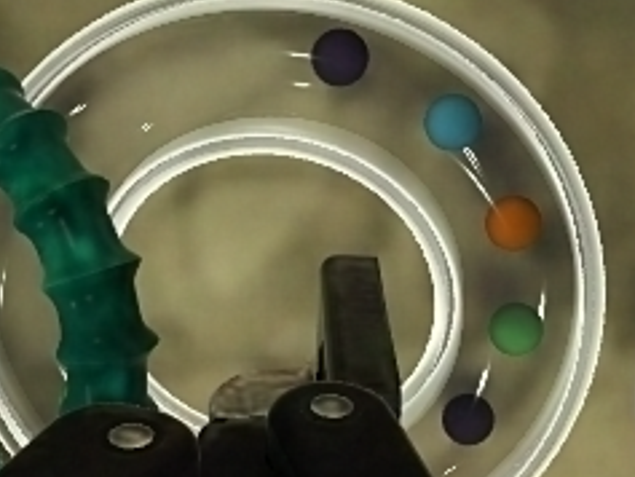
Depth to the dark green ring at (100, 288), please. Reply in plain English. About 5.7 inches from the camera.
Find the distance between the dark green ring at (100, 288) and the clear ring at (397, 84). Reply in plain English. About 1.6 inches.
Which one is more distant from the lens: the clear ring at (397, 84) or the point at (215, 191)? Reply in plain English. I'd go with the point at (215, 191).
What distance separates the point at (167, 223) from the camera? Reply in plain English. Its depth is about 7.3 inches.
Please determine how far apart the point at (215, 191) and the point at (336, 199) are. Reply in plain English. Just about 0.6 inches.
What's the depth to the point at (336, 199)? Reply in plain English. It's roughly 7.2 inches from the lens.
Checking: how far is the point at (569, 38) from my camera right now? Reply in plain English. The point at (569, 38) sits about 6.8 inches away.
